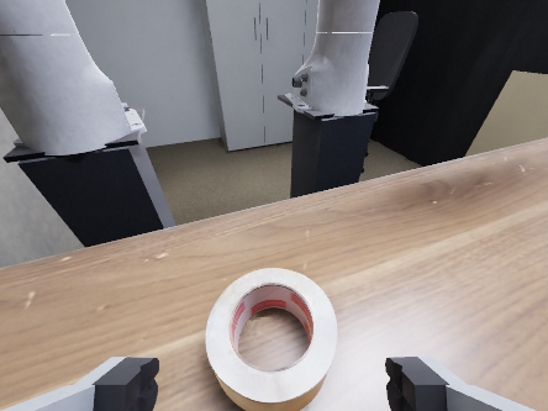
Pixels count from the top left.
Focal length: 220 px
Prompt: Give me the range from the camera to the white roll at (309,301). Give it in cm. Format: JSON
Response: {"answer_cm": 12.2}

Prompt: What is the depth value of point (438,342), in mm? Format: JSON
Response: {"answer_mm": 129}

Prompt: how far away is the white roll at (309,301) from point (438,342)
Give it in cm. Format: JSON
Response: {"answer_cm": 8.4}

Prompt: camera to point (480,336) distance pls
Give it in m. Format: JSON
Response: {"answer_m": 0.131}

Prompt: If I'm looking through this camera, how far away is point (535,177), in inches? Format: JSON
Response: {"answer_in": 10.9}

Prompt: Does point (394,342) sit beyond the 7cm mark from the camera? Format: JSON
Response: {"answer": true}

